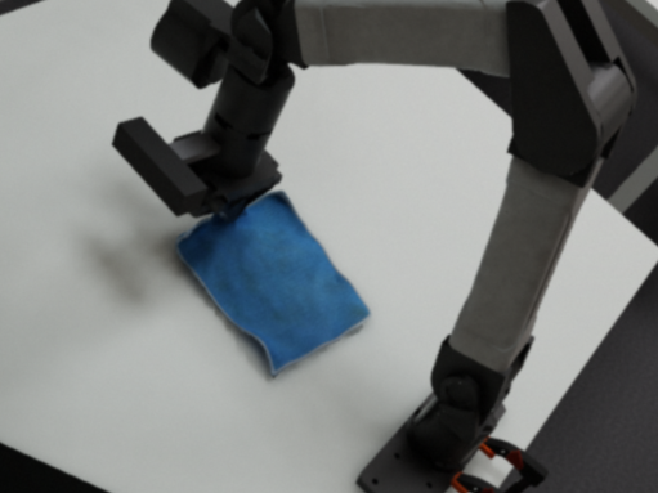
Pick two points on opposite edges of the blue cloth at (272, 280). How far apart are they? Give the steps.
Real size ≈ 16.0 cm
Edges: (230, 222), (321, 347)
Size in pixels = √((321 - 230)² + (347 - 222)²) = 155 px
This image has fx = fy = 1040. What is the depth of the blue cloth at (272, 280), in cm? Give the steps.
Depth = focal length × real size / size in pixels = 1040 × 16.0 / 155 = 107.4 cm
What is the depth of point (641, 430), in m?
2.34
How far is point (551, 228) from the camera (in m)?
0.79
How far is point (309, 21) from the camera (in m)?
0.79
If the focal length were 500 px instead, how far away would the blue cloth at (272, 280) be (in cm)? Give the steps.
Depth = focal length × real size / size in pixels = 500 × 16.0 / 155 = 51.6 cm
